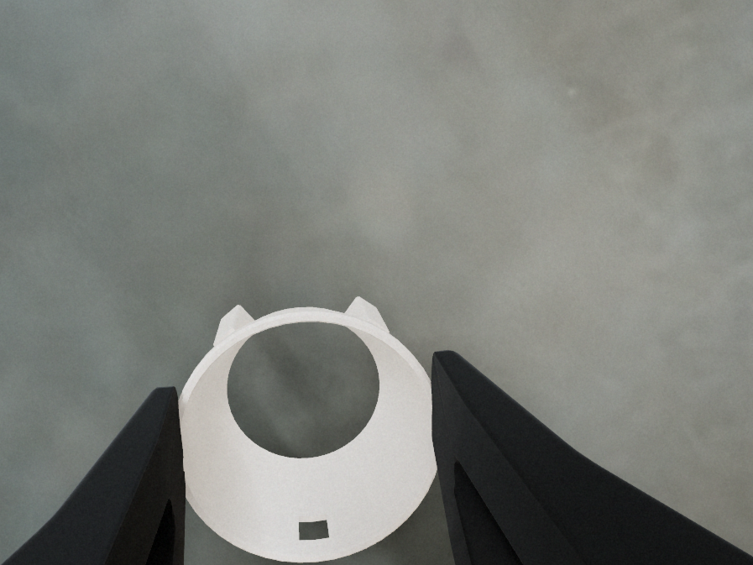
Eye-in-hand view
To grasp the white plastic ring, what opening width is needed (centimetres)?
Approximately 3.6 centimetres.

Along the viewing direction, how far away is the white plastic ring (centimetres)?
Maybe 12.6 centimetres.

